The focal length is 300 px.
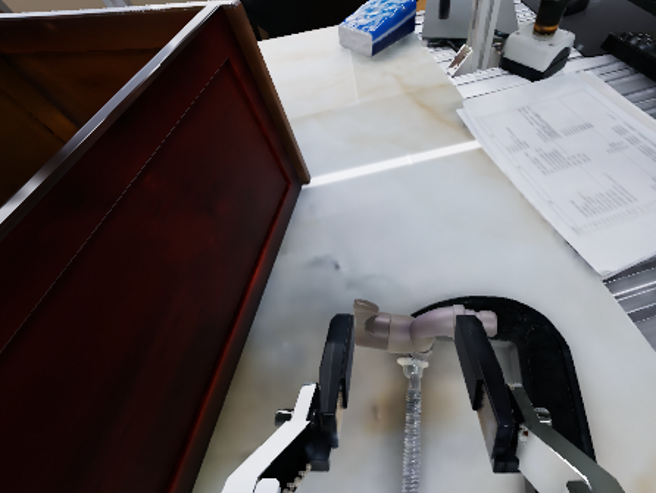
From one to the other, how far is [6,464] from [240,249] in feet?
0.57

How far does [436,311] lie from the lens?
19.0cm

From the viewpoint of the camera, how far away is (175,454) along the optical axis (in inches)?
9.87

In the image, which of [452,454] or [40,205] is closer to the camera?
[40,205]

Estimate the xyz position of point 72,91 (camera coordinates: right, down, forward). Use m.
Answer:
(-0.254, -0.165, 0.370)

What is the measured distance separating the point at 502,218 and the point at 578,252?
0.08 meters

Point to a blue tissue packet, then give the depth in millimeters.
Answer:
(355,31), 525 millimeters

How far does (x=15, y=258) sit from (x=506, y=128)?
462 mm

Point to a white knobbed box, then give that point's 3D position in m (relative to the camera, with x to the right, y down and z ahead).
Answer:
[540, 41], at (0.323, -0.307, 0.381)

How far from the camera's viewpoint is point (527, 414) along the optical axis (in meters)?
0.09

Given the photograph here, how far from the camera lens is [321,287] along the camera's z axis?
32.2cm

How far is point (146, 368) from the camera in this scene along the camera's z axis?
0.723ft

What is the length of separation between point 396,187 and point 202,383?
0.900ft

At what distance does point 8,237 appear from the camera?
0.15m

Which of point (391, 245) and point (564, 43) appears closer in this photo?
point (391, 245)

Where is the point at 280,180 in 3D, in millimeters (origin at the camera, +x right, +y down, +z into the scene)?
(-44, -77, 357)

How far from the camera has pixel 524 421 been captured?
88mm

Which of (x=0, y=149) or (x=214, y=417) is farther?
(x=0, y=149)

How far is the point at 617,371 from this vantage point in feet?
0.69
